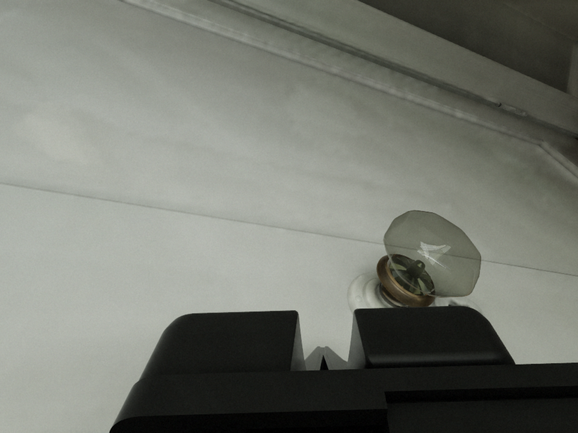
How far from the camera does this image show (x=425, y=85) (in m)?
0.75

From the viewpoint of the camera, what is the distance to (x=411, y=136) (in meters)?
0.51

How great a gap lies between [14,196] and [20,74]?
17.6cm

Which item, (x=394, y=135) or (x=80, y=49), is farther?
(x=394, y=135)

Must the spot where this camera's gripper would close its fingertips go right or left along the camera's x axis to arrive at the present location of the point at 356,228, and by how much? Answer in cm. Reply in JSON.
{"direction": "right", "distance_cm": 4.4}

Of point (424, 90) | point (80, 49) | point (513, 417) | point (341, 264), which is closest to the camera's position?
point (513, 417)

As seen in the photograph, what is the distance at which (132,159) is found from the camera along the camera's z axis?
264mm

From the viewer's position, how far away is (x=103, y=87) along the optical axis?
33.0 cm

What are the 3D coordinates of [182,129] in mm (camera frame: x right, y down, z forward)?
(-96, -81, 318)

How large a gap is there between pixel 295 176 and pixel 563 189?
1.829 ft

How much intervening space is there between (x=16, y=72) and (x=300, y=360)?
0.37 m

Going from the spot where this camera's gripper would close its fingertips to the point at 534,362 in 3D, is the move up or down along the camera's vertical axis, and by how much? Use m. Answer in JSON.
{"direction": "down", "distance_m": 0.035}

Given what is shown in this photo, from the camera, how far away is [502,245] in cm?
34.5

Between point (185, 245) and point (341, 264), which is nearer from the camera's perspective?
point (185, 245)

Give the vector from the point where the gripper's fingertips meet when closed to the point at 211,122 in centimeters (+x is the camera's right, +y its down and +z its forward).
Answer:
(-9.2, -16.0, 19.0)

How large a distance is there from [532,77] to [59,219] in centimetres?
111.6

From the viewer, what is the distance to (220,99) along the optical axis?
0.39 metres

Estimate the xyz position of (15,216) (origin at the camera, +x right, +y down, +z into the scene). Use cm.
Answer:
(-13.8, 0.0, 18.2)

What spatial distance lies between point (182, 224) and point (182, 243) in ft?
0.05

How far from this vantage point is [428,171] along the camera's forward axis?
428mm

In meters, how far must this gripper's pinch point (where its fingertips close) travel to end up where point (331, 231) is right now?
0.13

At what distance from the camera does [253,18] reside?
25.88 inches

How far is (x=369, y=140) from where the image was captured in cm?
44.2

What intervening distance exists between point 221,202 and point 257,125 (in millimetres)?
144

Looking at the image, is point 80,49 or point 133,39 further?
point 133,39

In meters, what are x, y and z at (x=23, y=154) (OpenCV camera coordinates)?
(-0.173, -0.041, 0.235)

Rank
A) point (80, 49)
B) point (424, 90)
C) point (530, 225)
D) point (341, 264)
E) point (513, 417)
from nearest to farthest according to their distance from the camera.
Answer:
1. point (513, 417)
2. point (341, 264)
3. point (80, 49)
4. point (530, 225)
5. point (424, 90)
